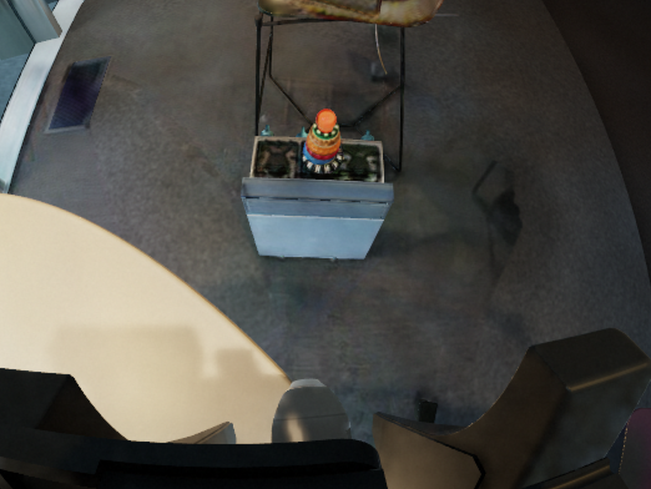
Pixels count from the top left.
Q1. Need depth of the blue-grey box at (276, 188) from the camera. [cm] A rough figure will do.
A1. 94 centimetres.

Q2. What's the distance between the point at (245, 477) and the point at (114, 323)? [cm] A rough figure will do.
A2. 27 centimetres.

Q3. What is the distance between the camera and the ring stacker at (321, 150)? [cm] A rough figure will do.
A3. 99 centimetres.

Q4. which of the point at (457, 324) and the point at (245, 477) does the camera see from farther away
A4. The point at (457, 324).

